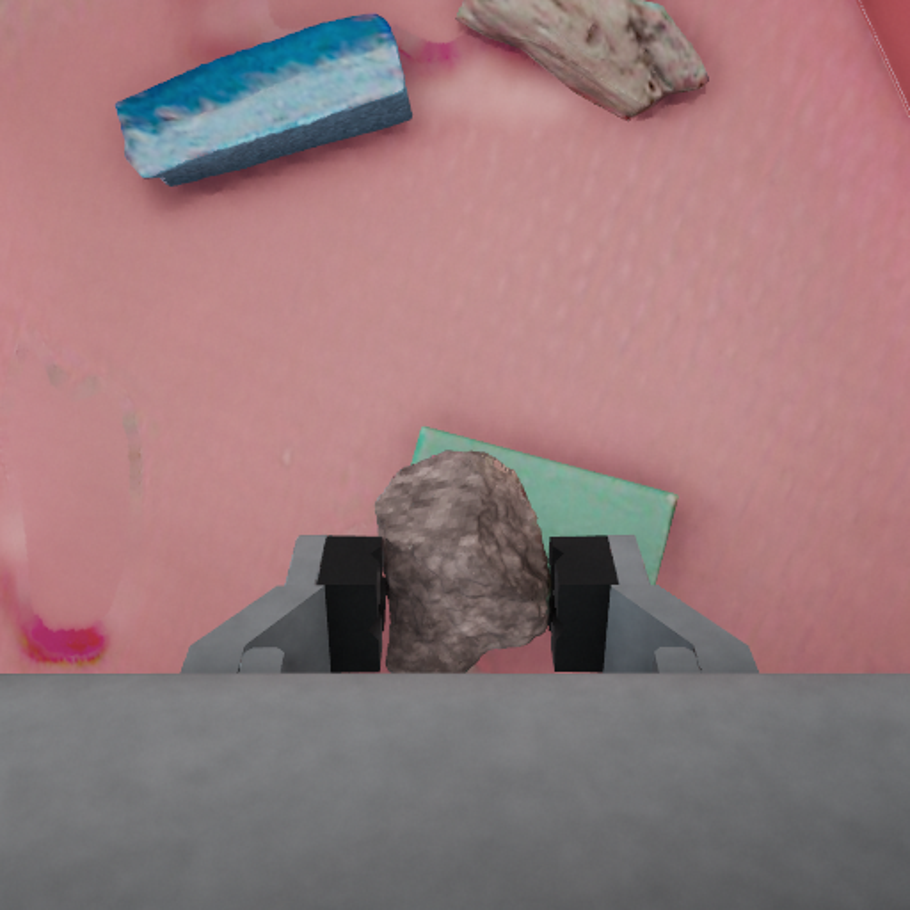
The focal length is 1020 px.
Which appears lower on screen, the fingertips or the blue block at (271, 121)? the fingertips
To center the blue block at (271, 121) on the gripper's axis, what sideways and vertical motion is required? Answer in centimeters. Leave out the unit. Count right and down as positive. [-5, -6]
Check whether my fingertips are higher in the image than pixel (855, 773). yes
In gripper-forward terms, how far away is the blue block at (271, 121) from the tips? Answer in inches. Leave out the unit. 4
